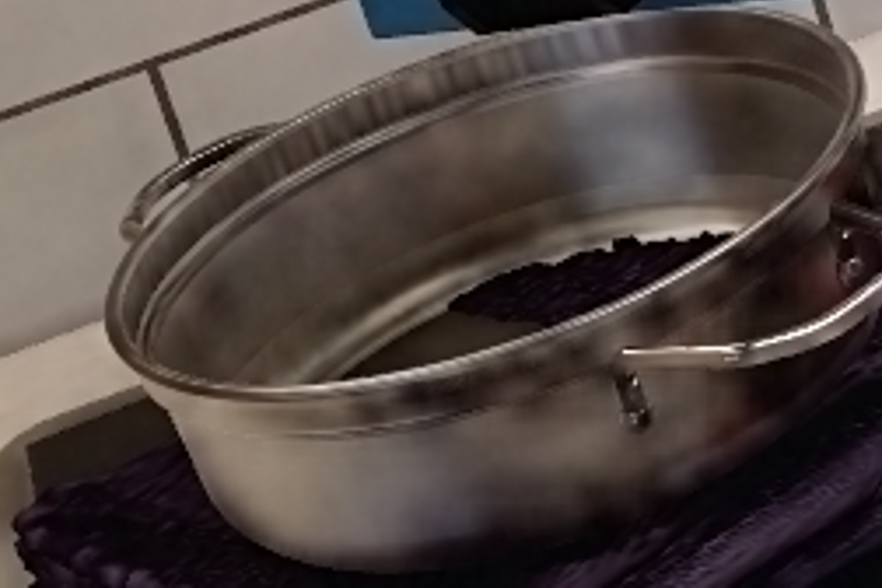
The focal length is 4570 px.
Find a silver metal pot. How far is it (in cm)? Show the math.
Position in the image: (309, 439)
Endpoints: (177, 426), (863, 158)
Size in the image = √((863 − 177)² + (426 − 158)²) = 736 px
True size ≈ 8.7 cm
Depth = focal length × true size / size in the image = 4570 × 8.7 / 736 = 54.0 cm
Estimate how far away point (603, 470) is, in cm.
52.8
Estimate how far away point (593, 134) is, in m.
0.61
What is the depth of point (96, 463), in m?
0.63
